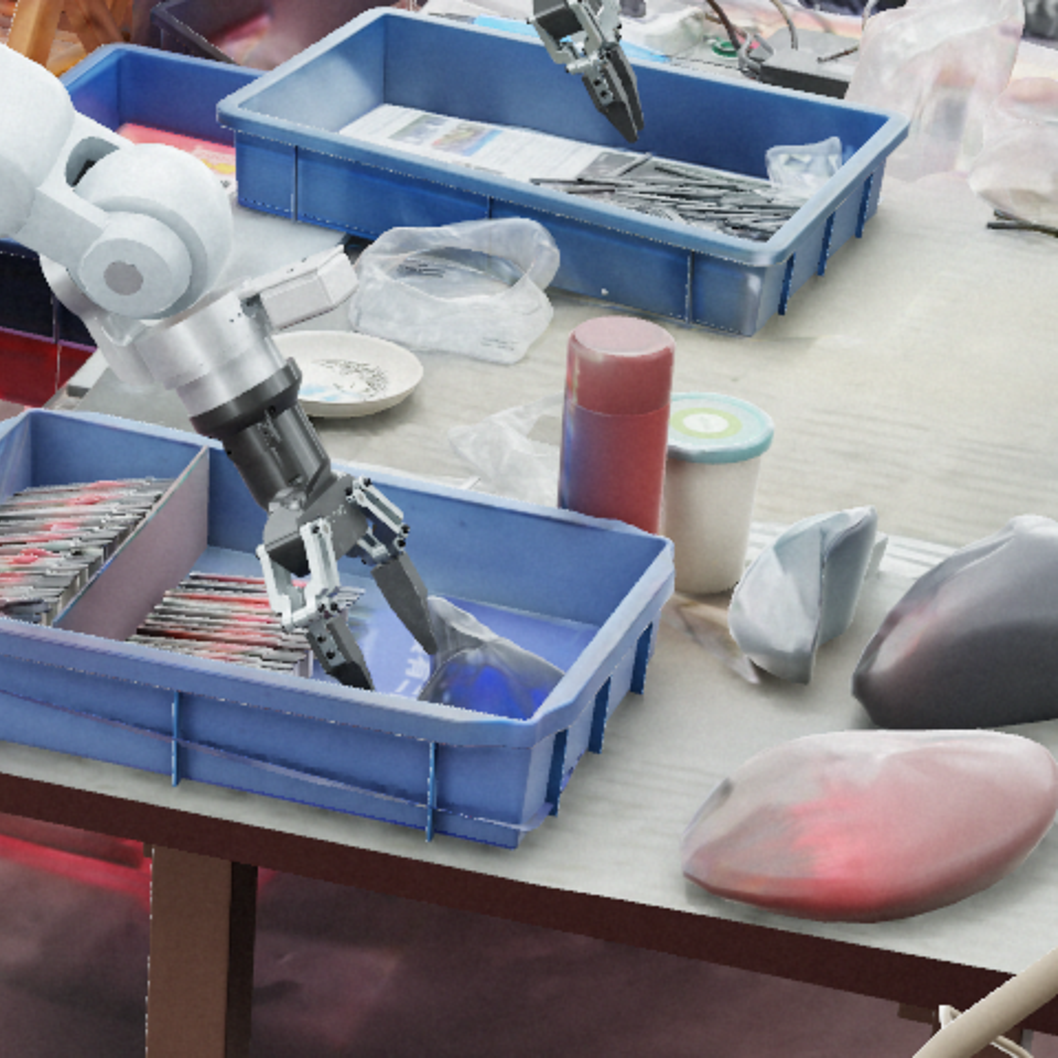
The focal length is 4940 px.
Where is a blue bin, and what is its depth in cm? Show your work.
Position in the image: (433, 192)
Edges: (220, 100), (861, 232)
Apparent size = sqrt((861 - 220)^2 + (232 - 100)^2) = 654 px
True size ≈ 46.6 cm
Depth = focal length * true size / apparent size = 4940 * 46.6 / 654 = 352.0 cm
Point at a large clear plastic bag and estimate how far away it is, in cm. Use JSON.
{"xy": [508, 278], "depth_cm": 344.6}
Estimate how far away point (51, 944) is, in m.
3.858
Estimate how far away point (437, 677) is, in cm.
288.1
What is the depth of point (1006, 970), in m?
2.647
